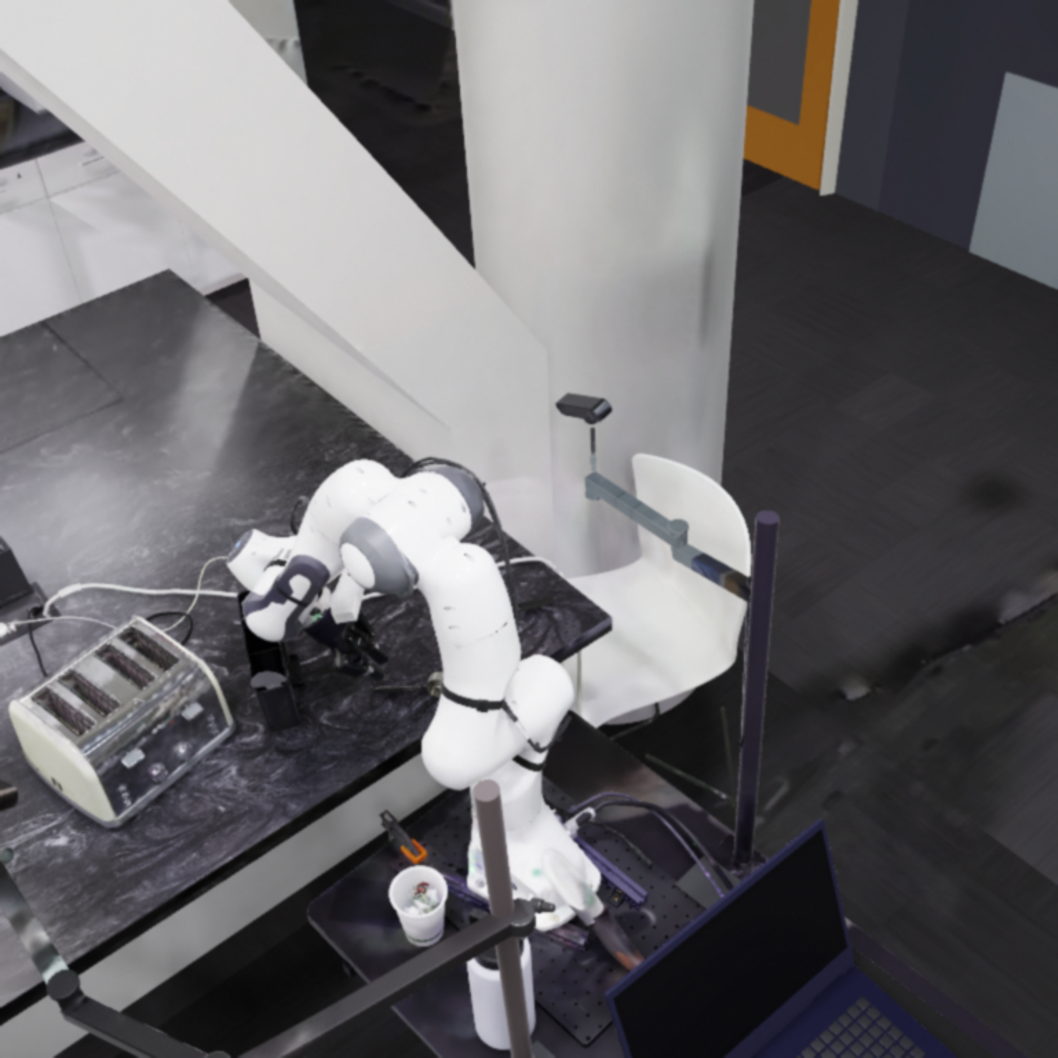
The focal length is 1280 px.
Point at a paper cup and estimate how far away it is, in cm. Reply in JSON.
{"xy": [429, 933], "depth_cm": 198.9}
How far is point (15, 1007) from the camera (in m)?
1.902
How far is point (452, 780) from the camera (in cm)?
178.0
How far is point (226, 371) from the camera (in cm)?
310.3
